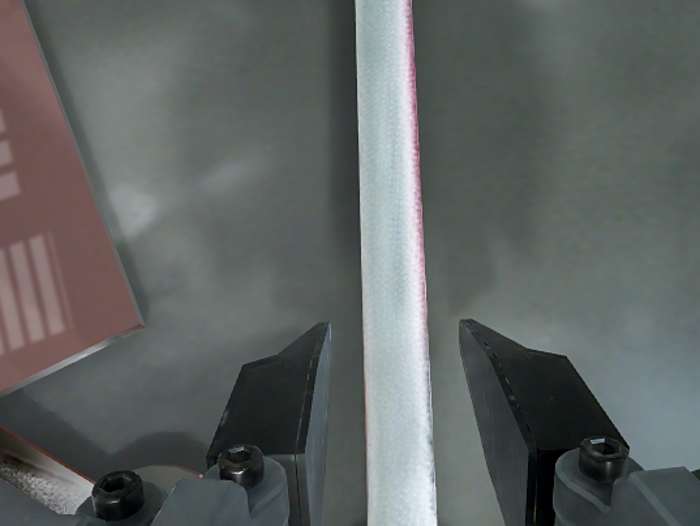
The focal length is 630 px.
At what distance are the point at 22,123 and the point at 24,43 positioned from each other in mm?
21

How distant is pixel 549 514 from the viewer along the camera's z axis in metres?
0.08

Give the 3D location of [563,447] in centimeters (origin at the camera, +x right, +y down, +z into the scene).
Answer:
(2.7, 2.3, 7.8)

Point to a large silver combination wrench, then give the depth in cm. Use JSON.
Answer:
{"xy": [409, 495], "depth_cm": 12.6}

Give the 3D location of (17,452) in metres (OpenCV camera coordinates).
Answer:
(-0.068, 0.039, 0.130)

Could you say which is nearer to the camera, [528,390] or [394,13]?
[528,390]

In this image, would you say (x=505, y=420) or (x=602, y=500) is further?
(x=505, y=420)

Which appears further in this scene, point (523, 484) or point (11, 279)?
point (11, 279)

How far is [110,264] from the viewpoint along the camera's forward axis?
14.3 cm

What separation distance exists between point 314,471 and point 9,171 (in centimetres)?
10.6

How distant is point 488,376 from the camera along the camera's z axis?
10.4cm

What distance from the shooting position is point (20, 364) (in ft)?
0.45

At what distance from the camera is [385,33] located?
0.511 feet

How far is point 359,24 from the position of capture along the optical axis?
0.16 m

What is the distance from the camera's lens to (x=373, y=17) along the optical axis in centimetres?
15.7

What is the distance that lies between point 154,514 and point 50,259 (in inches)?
3.65

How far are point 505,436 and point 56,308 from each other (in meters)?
0.10

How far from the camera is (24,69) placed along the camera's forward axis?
0.15m
